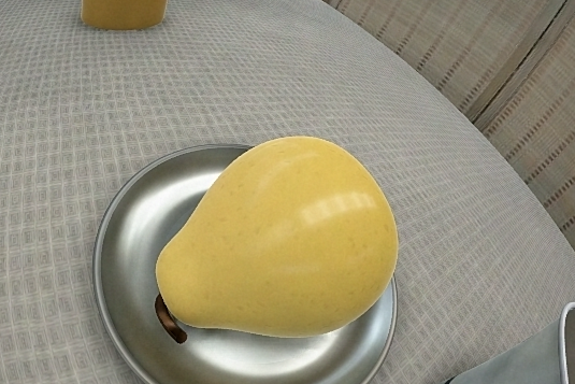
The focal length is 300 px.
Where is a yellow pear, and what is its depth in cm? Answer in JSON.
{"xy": [268, 269], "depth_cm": 7.7}
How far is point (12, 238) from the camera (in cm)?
9.3
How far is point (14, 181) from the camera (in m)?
0.108
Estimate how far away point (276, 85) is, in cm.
26.4
